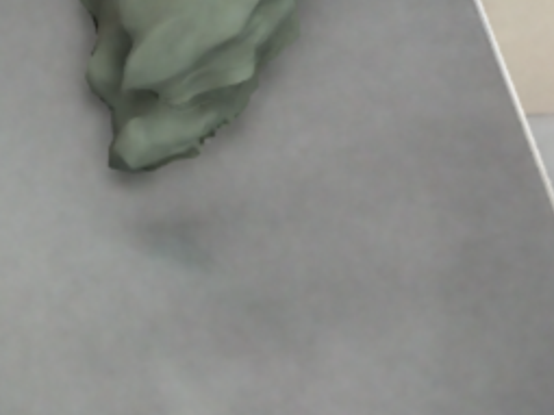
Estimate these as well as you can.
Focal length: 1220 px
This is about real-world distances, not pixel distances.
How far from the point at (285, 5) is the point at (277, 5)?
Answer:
0.004 m
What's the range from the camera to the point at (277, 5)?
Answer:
0.400 m
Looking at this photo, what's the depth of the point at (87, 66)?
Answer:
0.384 m
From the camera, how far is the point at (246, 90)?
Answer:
0.397 m
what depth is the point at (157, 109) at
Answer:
0.376 m
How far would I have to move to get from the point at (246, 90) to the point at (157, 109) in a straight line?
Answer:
0.035 m
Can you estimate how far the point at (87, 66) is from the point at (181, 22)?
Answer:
0.037 m
